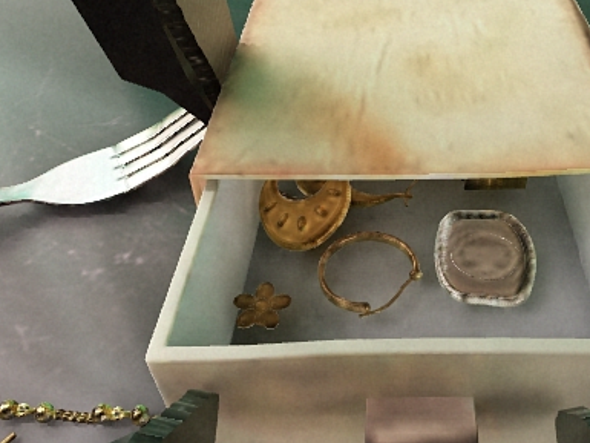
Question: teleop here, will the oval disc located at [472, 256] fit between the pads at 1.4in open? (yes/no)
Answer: Yes.

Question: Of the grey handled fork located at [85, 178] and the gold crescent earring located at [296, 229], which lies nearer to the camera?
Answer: gold crescent earring

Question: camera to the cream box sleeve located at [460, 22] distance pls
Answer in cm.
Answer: 13.8

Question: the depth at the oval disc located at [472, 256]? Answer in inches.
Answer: 4.8

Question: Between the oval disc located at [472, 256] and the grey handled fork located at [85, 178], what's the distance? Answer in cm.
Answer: 11.0

